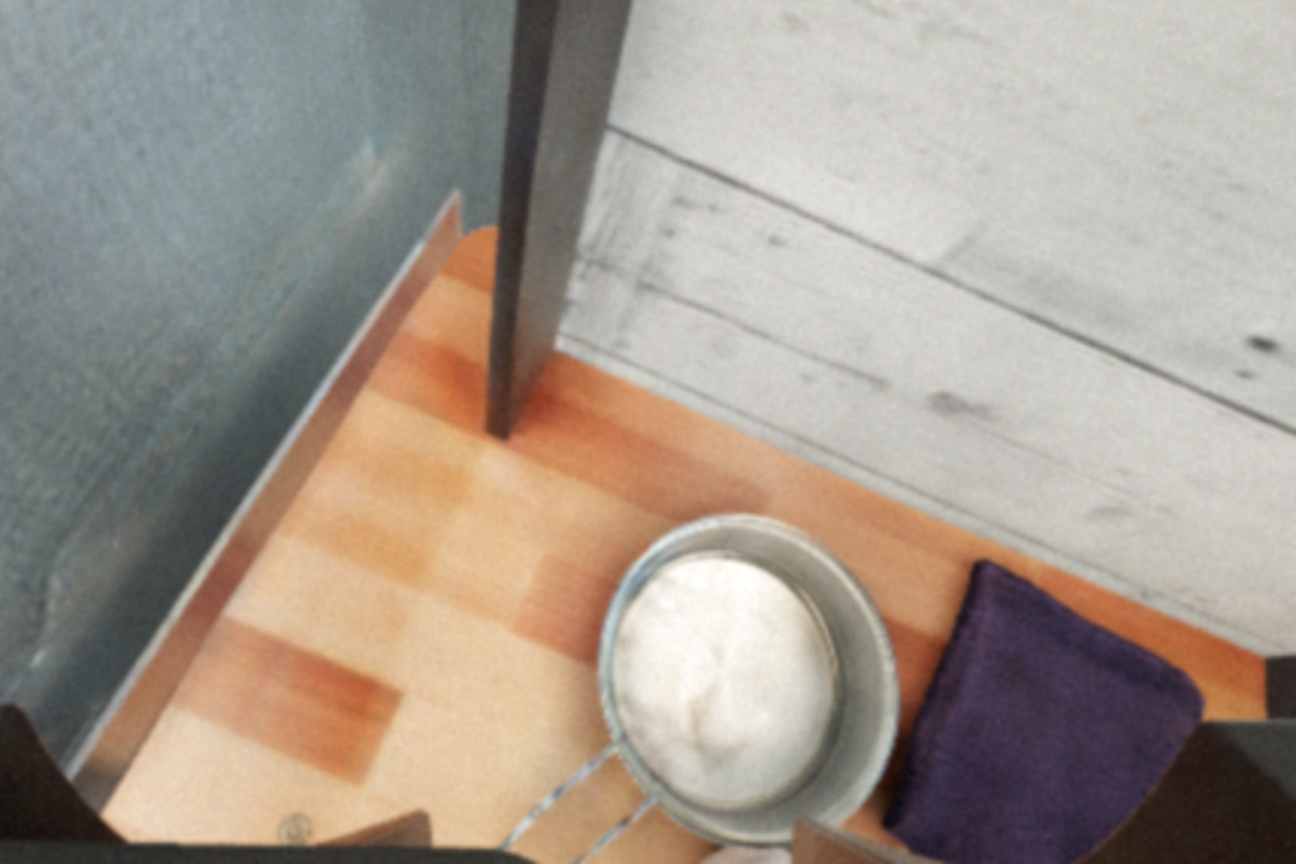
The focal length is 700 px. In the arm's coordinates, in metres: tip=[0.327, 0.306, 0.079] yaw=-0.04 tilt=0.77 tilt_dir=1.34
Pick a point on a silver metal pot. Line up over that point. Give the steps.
Silver metal pot: pixel (711, 623)
Going straight down, the gripper lands at: (563, 791)
Offset right in the picture ≈ 0.051 m
Offset up in the picture ≈ 0.053 m
Picture right, in the arm's axes = (cos(yaw), sin(yaw)) = (cos(-0.04), sin(-0.04)) = (0.999, -0.040)
Picture up, in the arm's axes = (-sin(yaw), cos(yaw)) = (0.040, 0.999)
Move = offset right × picture right + offset up × picture up = 0.051 × (0.999, -0.040) + 0.053 × (0.040, 0.999) = (0.053, 0.051) m
Goal = tip + move = (0.327, 0.306) + (0.053, 0.051) = (0.380, 0.357) m
Length of the move = √(0.053² + 0.051²) = 0.074 m
Lined up before the move (within 0.02 m)? 0.074 ≥ 0.02, so no
